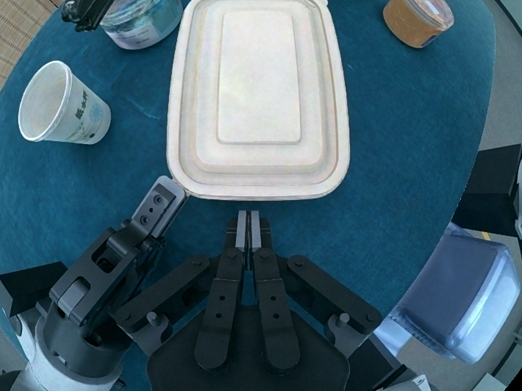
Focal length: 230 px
[request] Fingertips to the white cup located at [62, 108], what's the distance?
[reply] The white cup located at [62, 108] is 17.3 cm away.
[request] For a straight-on approach to the surface at [417, 303], what lateral and vertical repositioning does the gripper need first?
[reply] 31.9 cm right and 25.2 cm down.
[request] The clear round tub located at [151, 26]: left or right of the hand?
[reply] Hmm, left.
[request] What horizontal-and-vertical displacement aligns the gripper with the surface at [457, 260]?
[reply] Translate 38.8 cm right and 16.5 cm down.
[request] The distance from the gripper fingertips to the surface at [240, 13] is what?
[reply] Roughly 16.5 cm.
[request] Along the gripper's pointing direction, how far is the fingertip plane from the clear round tub located at [151, 26]?
[reply] I'd say 12.2 cm.
